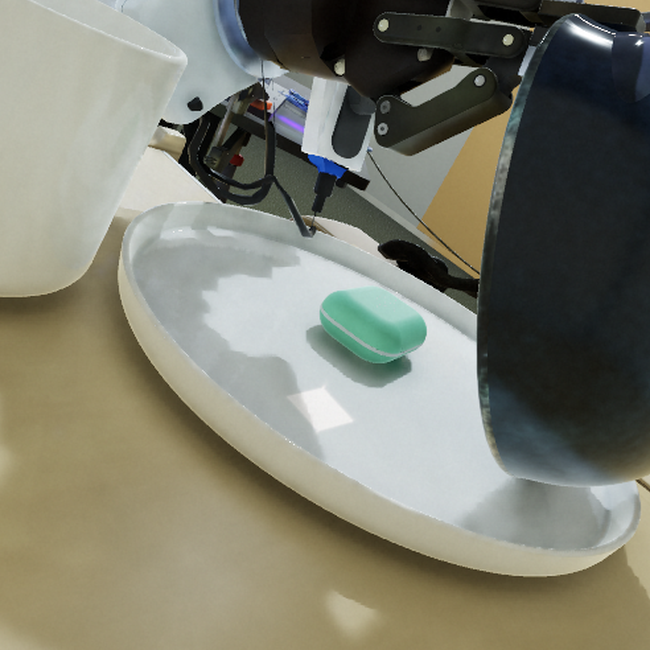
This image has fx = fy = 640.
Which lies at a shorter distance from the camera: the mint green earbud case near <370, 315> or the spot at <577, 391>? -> The spot at <577, 391>.
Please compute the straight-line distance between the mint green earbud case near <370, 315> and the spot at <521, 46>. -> 12.8 centimeters.
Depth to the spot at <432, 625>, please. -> 18.5 centimeters.
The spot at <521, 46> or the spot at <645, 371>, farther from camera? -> The spot at <521, 46>.
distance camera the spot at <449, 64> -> 28.4 centimeters.
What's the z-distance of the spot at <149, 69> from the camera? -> 18.8 centimeters.
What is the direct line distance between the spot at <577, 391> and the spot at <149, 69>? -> 16.1 centimeters.
